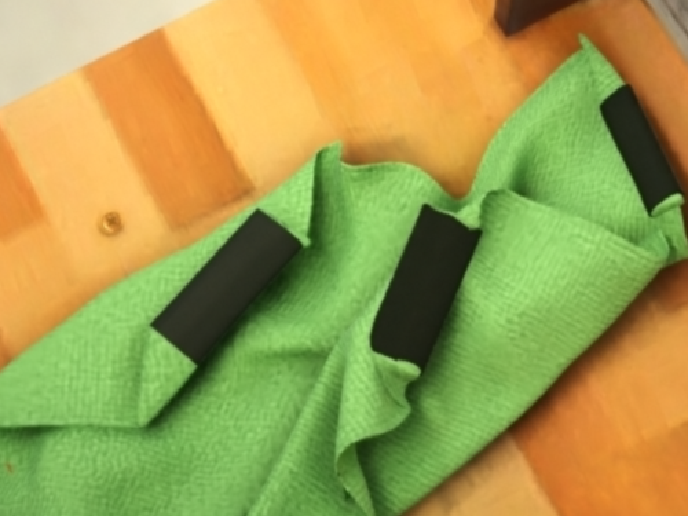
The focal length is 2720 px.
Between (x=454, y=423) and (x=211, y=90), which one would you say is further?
(x=211, y=90)

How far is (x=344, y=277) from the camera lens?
82.5 cm

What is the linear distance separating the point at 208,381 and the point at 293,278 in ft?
0.136

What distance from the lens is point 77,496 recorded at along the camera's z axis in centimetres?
80.4

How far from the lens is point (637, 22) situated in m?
0.862

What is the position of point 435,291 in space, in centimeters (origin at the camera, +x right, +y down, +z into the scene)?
(2.7, 1.0, 79.7)

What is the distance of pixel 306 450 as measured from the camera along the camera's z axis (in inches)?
31.39

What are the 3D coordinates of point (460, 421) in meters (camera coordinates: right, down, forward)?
(0.035, 0.049, 0.809)

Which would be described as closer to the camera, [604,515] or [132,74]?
[604,515]

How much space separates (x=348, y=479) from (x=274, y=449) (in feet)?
0.111

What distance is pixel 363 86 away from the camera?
2.817 ft

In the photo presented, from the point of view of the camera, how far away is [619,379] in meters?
0.821

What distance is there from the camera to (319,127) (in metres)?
0.855

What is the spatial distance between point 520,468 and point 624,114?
0.114 metres

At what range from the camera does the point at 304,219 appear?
82.4 centimetres

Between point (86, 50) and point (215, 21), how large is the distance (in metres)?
0.639
